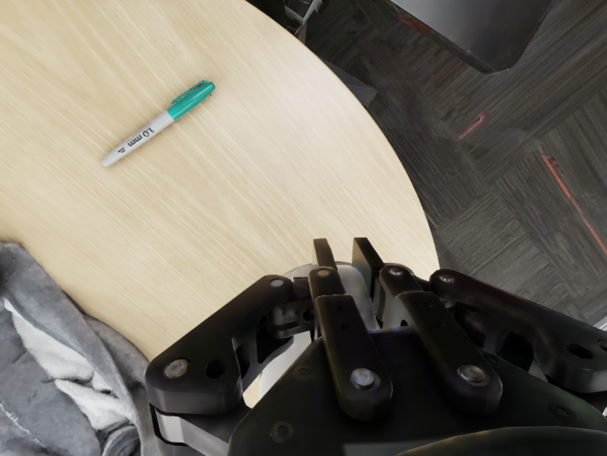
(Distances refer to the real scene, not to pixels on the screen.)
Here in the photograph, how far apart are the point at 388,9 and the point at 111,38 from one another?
25.2 centimetres

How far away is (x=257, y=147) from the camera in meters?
0.330

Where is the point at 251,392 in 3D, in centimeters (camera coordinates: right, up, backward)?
(-6.6, -20.9, -40.6)

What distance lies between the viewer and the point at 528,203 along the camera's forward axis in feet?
3.777

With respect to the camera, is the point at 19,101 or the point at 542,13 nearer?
the point at 542,13

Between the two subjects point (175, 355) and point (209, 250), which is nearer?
point (175, 355)

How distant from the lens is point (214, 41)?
303 mm

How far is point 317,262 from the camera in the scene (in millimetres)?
144

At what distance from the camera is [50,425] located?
355 millimetres

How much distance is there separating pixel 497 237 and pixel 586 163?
0.387 m

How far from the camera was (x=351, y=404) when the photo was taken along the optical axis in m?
0.067

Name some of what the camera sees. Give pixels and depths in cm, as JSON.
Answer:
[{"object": "marker pen", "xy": [161, 124], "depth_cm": 30.8}]

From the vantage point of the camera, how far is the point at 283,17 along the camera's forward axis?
63.8 centimetres

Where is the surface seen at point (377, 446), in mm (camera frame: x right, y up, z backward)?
(15, -43, -64)

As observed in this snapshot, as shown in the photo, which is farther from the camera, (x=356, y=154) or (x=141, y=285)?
(x=141, y=285)

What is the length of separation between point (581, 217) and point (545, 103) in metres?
0.447

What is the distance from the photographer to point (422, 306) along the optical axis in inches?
3.82

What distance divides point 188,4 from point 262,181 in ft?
0.570
